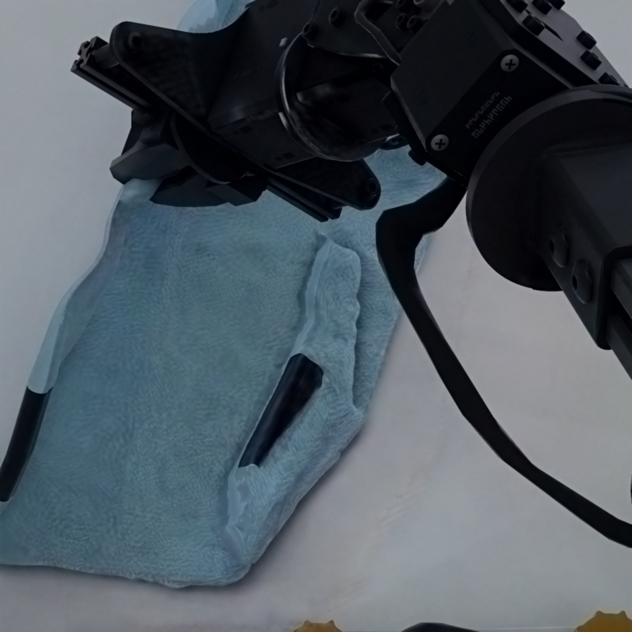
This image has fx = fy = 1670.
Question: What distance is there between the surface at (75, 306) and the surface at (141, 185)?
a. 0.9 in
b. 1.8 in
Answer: b

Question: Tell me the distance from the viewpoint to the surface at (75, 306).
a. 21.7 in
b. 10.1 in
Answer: a

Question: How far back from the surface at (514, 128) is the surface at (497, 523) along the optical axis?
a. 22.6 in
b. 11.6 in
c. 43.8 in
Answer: b

